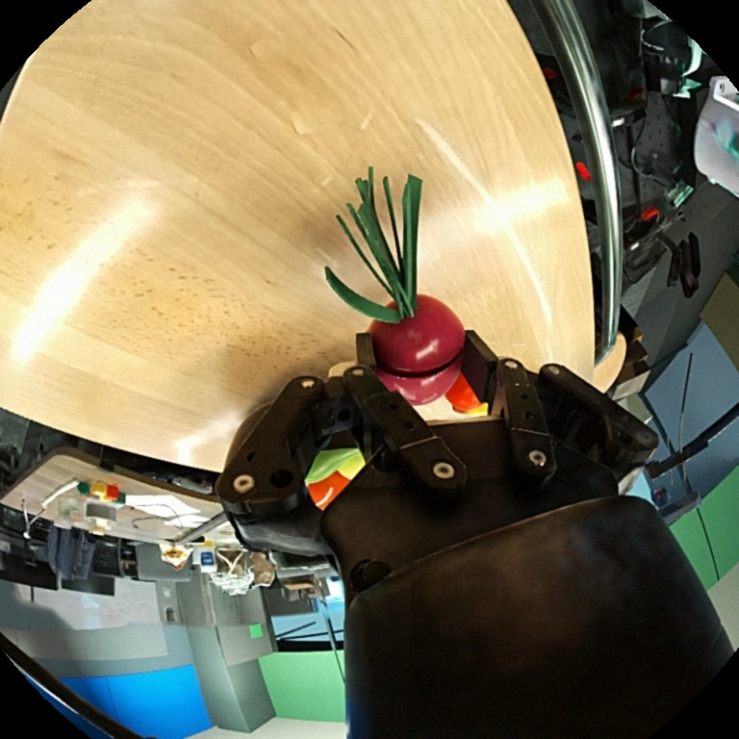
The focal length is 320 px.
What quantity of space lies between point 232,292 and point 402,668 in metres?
0.175

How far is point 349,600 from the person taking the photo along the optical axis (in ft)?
0.160

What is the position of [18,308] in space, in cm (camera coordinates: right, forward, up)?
(-21.7, 10.7, 3.8)

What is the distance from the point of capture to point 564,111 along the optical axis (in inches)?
9.52

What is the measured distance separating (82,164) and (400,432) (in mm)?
169

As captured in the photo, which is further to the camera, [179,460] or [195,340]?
[179,460]

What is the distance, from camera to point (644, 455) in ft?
0.240

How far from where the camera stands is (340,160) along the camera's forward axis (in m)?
0.119

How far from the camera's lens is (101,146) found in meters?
0.075

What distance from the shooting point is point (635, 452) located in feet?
0.239

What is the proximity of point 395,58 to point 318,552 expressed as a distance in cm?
17.4

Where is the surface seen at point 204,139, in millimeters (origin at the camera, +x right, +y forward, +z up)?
(-67, 93, 93)

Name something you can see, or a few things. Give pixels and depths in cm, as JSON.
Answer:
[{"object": "red onion", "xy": [408, 321], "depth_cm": 14.0}]

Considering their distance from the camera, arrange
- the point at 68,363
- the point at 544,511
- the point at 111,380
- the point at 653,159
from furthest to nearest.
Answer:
the point at 653,159 > the point at 111,380 > the point at 68,363 > the point at 544,511

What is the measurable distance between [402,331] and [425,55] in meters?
0.125

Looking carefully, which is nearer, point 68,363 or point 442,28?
point 442,28

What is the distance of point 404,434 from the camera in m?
0.083

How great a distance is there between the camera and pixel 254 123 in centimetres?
9.5
